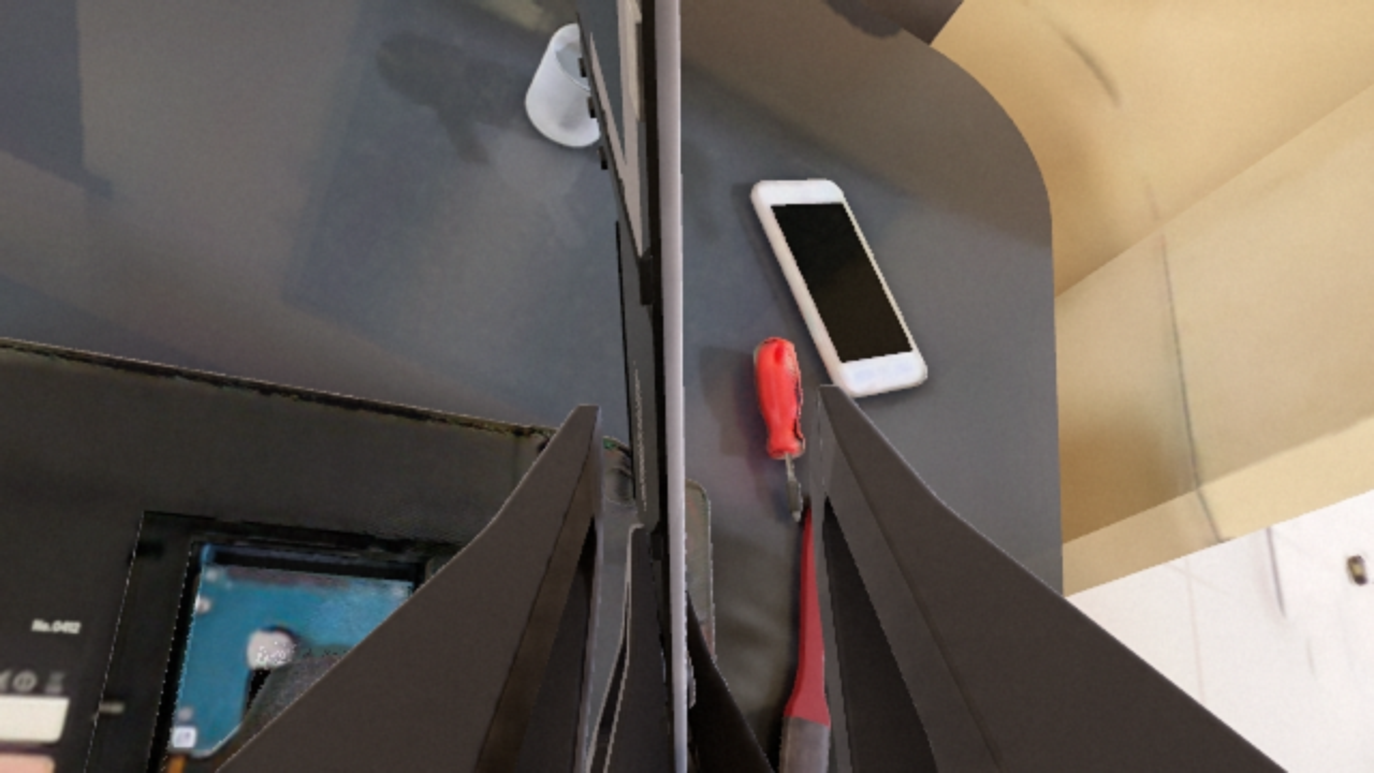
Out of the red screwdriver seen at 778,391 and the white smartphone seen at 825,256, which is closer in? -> Going with the red screwdriver.
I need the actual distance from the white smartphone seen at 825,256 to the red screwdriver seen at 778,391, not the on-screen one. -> approx 0.121 m
